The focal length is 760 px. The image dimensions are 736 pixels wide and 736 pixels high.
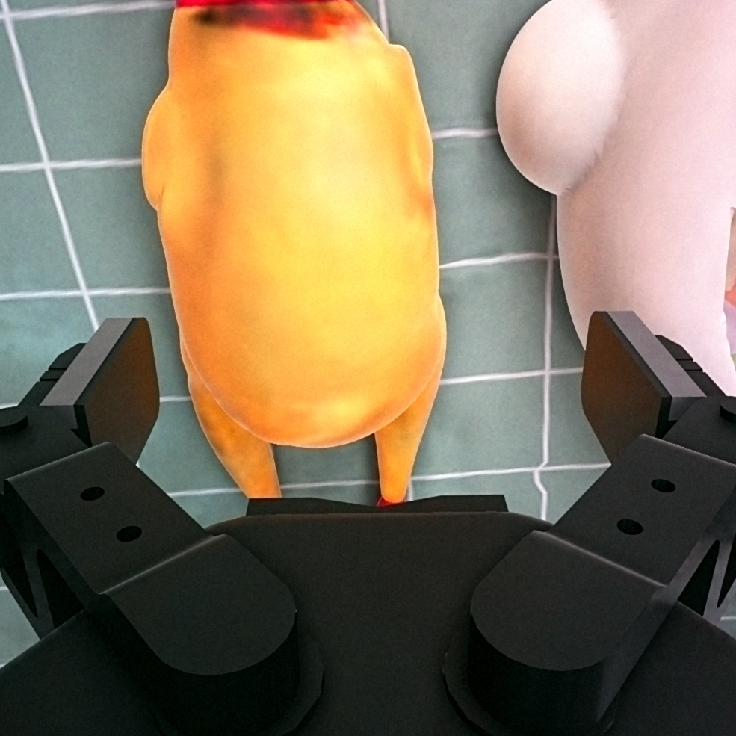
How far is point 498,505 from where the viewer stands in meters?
0.09

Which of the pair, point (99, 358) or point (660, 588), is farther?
point (99, 358)

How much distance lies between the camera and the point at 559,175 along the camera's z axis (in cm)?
19.9

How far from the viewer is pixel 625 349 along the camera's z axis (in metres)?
0.13

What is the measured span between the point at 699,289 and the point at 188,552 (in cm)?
15.6

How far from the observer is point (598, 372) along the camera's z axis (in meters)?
0.14

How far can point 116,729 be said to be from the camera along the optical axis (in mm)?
63

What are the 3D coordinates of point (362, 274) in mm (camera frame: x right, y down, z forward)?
(-1, -21, 170)

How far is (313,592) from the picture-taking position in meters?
0.08

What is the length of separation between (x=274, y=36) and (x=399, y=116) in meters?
0.03

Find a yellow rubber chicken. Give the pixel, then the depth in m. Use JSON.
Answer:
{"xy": [308, 309], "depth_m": 0.168}

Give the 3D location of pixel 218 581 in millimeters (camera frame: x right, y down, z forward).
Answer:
(-13, 19, 66)

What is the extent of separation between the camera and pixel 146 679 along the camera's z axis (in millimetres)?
63

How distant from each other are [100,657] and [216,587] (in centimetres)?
1.4

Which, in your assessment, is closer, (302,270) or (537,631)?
(537,631)

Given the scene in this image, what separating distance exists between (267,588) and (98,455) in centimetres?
3.4

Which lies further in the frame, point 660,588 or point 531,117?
point 531,117

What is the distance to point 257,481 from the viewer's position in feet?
0.84
